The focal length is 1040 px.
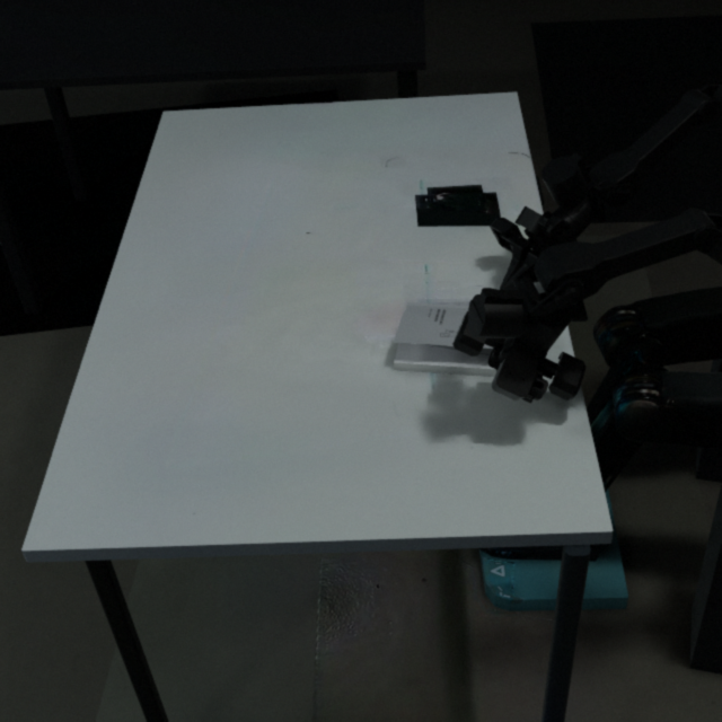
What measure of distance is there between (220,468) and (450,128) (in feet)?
3.317

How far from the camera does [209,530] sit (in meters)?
1.388

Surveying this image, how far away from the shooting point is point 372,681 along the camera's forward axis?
2034 mm

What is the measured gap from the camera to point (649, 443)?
2.458 metres

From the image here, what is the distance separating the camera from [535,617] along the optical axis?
2.119 metres

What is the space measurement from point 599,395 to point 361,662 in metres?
0.709

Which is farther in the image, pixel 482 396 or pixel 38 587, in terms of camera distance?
pixel 38 587

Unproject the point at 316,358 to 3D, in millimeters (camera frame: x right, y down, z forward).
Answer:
(-70, -4, 1637)

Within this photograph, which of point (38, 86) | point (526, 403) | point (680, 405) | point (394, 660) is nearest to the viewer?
point (526, 403)

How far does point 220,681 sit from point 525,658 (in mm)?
604

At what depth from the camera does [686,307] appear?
195.6 centimetres

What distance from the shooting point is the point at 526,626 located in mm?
2104

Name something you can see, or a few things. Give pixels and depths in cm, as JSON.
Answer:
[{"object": "teal slab", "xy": [534, 590], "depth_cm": 212.2}]

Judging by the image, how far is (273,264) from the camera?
1.835m

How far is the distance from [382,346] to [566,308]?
37.3 cm

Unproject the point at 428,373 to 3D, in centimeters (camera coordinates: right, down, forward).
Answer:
(10.3, 2.0, 159.2)

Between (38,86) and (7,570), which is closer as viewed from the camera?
(7,570)

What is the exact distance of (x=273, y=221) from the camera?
1938 millimetres
